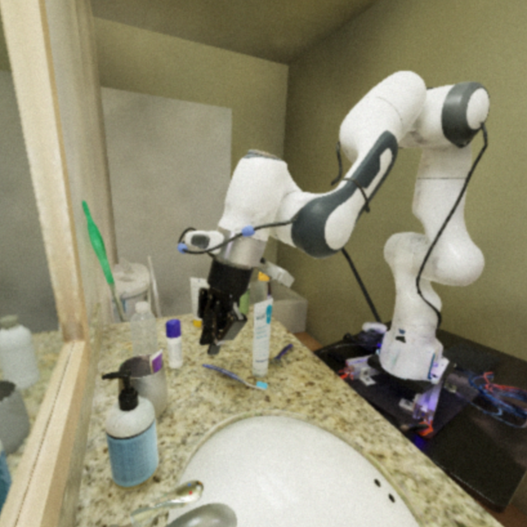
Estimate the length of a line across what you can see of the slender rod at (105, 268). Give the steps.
Actual span: about 38.5 cm
Endpoints: (83, 201), (123, 321)
Span in the image = sqrt((123 - 83)^2 + (321 - 201)^2) = 126 px
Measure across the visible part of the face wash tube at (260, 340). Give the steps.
Actual span: about 16.8 cm
Endpoints: (258, 369), (263, 301)
Span in the image = sqrt((263 - 258)^2 + (369 - 301)^2) = 68 px
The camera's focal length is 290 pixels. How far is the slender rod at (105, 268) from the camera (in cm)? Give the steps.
Distance = focal length * actual span / span in the image = 290 * 38.5 / 126 = 88.6 cm
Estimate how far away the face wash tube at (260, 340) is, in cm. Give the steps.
Distance = focal length * actual span / span in the image = 290 * 16.8 / 68 = 71.6 cm
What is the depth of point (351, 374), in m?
0.90
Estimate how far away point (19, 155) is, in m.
0.35
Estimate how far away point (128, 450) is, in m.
0.41
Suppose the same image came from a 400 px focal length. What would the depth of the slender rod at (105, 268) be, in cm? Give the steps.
Distance = focal length * actual span / span in the image = 400 * 38.5 / 126 = 122.2 cm
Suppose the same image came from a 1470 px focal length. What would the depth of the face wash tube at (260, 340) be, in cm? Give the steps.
Distance = focal length * actual span / span in the image = 1470 * 16.8 / 68 = 363.2 cm
